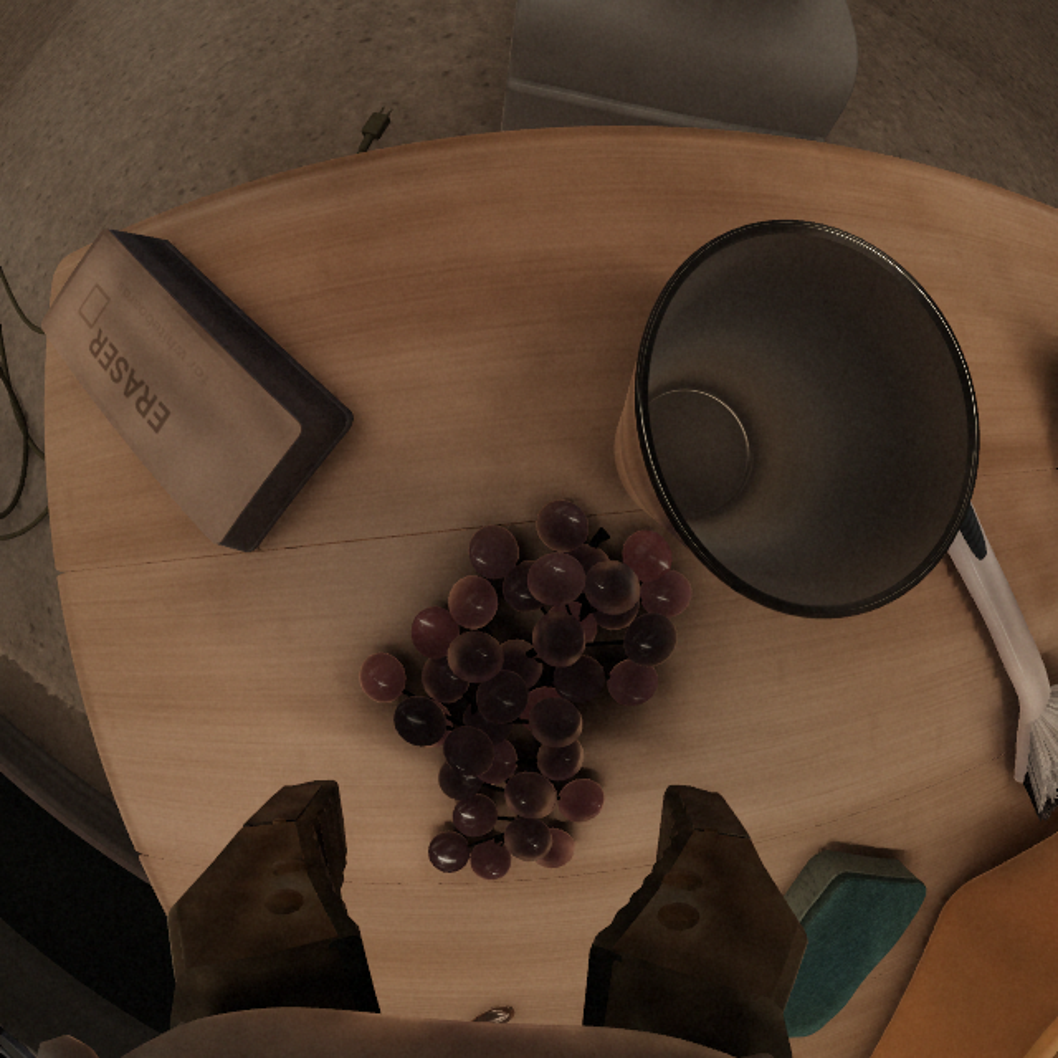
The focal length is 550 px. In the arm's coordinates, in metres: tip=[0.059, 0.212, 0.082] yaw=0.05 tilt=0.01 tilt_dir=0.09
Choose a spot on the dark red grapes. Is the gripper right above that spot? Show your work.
Dark red grapes: pixel (562, 576)
Where the gripper would land: (504, 763)
Gap right in the picture ≈ 0.018 m
Gap up in the picture ≈ 0.067 m
Picture right, in the arm's axes = (cos(yaw), sin(yaw)) = (cos(0.05), sin(0.05)) = (0.999, 0.050)
Picture up, in the arm's axes = (-sin(yaw), cos(yaw)) = (-0.050, 0.999)
Move = gap right × picture right + gap up × picture up = 0.018 × (0.999, 0.050) + 0.067 × (-0.050, 0.999) = (0.015, 0.068) m
Target = tip + move = (0.059, 0.212) + (0.015, 0.068) = (0.074, 0.280) m
Distance to move = √(0.015² + 0.068²) = 0.070 m
Lined up (within 0.02 m)? 0.070 ≥ 0.02, so no
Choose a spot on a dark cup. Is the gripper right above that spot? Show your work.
Dark cup: pixel (743, 420)
Where the gripper would land: (504, 763)
Gap right in the picture ≈ 0.083 m
Gap up in the picture ≈ 0.116 m
Picture right, in the arm's axes = (cos(yaw), sin(yaw)) = (cos(0.05), sin(0.05)) = (0.999, 0.050)
Picture up, in the arm's axes = (-sin(yaw), cos(yaw)) = (-0.050, 0.999)
Move = gap right × picture right + gap up × picture up = 0.083 × (0.999, 0.050) + 0.116 × (-0.050, 0.999) = (0.077, 0.120) m
Target = tip + move = (0.059, 0.212) + (0.077, 0.120) = (0.136, 0.332) m
Distance to move = √(0.077² + 0.120²) = 0.143 m
Lined up (within 0.02 m)? 0.143 ≥ 0.02, so no
